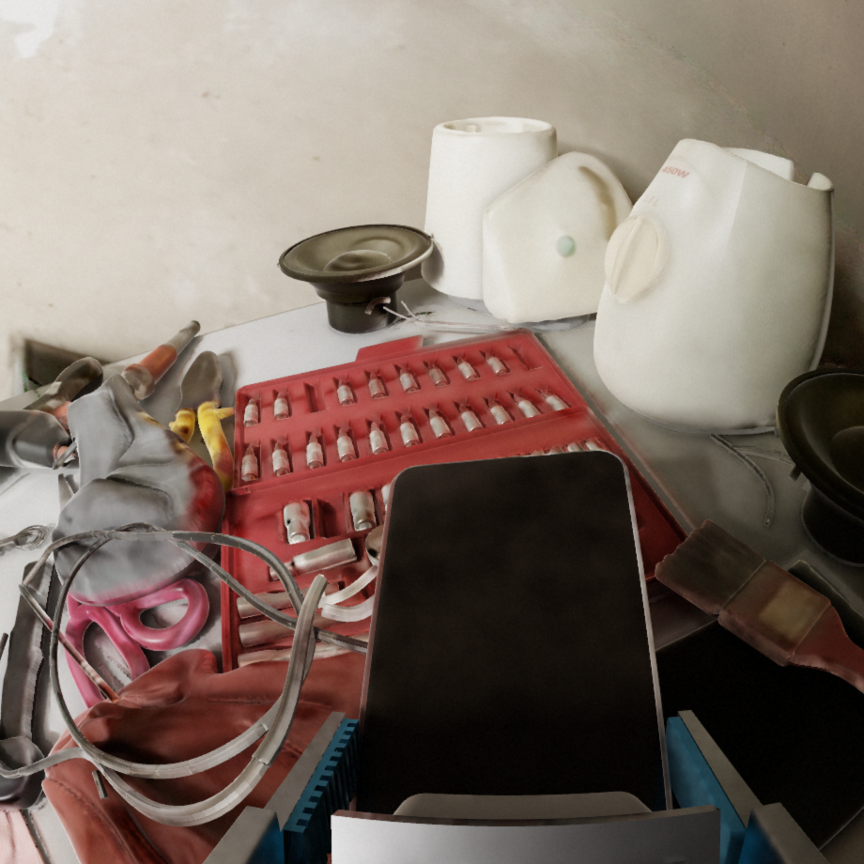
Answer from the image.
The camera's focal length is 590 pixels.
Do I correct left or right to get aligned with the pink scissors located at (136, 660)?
Left!
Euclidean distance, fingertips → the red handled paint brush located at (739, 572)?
Distance is 16.1 centimeters.
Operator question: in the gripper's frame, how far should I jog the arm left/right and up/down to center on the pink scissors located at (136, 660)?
To center the pink scissors located at (136, 660) on the tool axis, the gripper moves 18.0 centimeters left and 3.6 centimeters down.
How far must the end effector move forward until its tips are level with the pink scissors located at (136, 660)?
It's 9.9 centimeters.
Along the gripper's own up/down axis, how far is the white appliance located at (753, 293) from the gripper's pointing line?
Moving 15.4 centimeters up aligns it.
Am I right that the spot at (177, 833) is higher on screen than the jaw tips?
No.
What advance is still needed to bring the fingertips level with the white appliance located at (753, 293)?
Roughly 18.5 centimeters ahead of the tips.
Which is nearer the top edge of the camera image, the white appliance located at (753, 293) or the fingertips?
The white appliance located at (753, 293) is closer to the top edge than the fingertips.
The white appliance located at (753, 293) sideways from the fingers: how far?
Roughly 14.2 centimeters right for the white appliance located at (753, 293).
